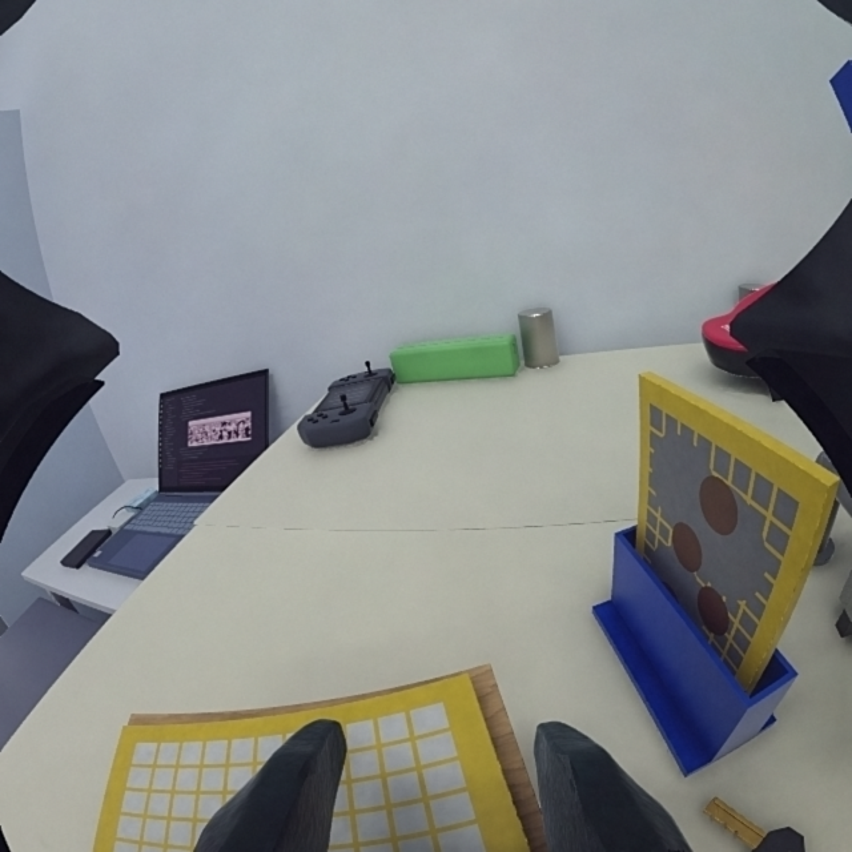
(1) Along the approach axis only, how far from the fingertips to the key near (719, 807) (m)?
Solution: 0.014 m
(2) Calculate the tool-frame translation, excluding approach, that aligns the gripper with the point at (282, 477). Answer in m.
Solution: left: 0.163 m, then up: 0.024 m
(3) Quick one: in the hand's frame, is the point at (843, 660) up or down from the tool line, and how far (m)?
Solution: down: 0.046 m
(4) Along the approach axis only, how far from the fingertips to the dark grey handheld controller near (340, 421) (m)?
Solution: 0.417 m
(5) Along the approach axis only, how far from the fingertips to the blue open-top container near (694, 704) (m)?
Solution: 0.049 m
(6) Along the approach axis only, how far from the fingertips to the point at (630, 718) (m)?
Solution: 0.072 m
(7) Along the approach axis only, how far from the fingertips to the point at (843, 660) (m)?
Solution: 0.042 m
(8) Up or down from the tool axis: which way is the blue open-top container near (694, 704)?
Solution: down
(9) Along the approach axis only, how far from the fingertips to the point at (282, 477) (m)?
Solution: 0.387 m
